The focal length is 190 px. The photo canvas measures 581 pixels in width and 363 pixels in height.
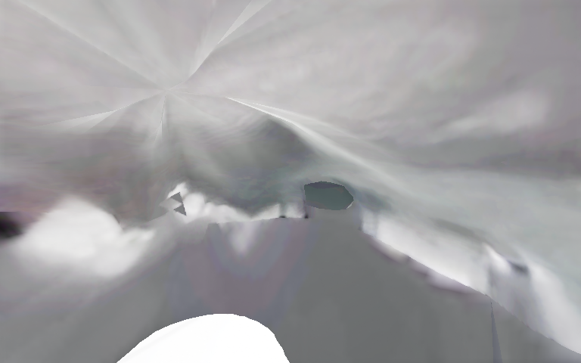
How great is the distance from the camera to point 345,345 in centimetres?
19.8

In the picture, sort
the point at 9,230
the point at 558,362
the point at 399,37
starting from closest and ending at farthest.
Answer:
the point at 399,37 → the point at 558,362 → the point at 9,230

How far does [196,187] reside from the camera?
31.7 centimetres

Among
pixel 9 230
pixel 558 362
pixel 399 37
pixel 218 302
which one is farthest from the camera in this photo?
pixel 218 302

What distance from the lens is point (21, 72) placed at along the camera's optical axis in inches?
3.08

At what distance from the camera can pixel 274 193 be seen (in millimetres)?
335

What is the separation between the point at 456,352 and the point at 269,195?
27.2 centimetres

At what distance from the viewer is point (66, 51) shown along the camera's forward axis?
0.246 feet

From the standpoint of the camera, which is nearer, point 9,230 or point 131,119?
point 131,119

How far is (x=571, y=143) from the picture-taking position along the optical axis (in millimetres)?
78

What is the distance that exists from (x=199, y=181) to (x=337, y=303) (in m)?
0.256

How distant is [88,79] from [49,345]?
29.3 centimetres

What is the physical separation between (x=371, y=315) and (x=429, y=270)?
0.075 m

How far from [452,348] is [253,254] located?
0.257m

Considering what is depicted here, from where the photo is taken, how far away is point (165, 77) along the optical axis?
0.260ft

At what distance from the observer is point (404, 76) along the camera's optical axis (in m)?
0.078

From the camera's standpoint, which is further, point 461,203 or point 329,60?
point 461,203

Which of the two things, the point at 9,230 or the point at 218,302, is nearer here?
the point at 9,230

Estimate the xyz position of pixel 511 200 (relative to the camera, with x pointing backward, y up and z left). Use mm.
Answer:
(-112, -11, -128)

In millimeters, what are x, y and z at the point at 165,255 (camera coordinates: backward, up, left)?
(-298, -113, 191)

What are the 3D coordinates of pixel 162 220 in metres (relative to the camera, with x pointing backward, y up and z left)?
(-0.282, -0.056, 0.186)

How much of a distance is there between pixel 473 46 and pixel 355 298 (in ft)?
0.764

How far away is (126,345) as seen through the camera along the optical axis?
0.790 ft
